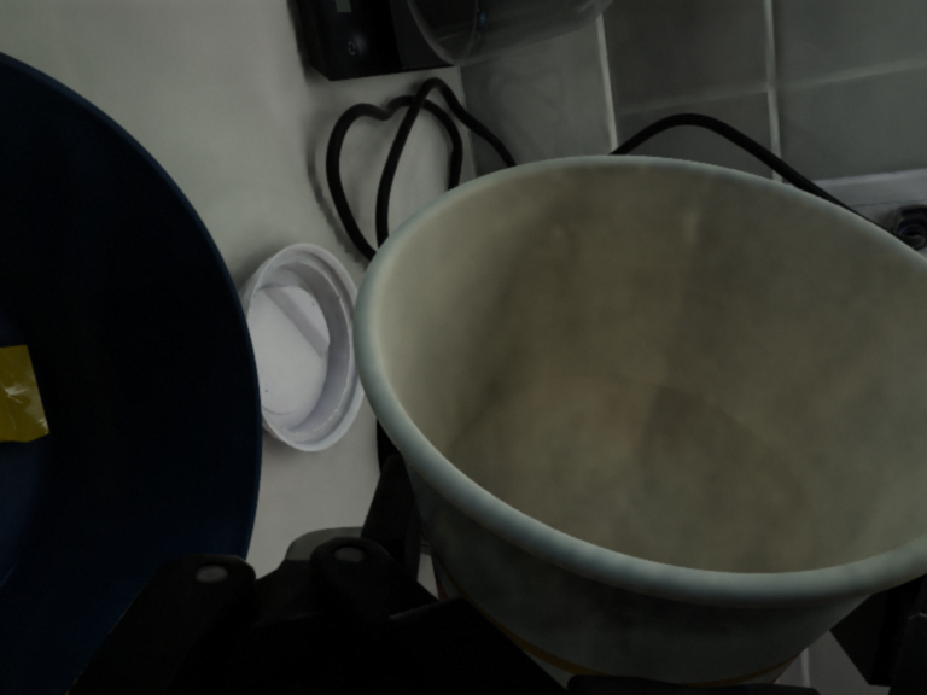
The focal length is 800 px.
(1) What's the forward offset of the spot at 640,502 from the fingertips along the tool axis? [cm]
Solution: Approximately 1.7 centimetres.
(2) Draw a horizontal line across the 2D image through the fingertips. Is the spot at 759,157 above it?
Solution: Yes.
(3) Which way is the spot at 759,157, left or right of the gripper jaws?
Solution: Right.
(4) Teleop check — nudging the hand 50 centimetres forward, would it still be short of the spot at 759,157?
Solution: No.
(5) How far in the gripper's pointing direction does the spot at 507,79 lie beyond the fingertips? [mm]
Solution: Approximately 426 millimetres.
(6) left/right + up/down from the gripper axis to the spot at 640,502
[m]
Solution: Right 0.013 metres; down 0.011 metres.
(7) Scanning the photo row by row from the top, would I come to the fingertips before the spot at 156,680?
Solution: Yes.
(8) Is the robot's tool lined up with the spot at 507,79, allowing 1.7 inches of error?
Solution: No.
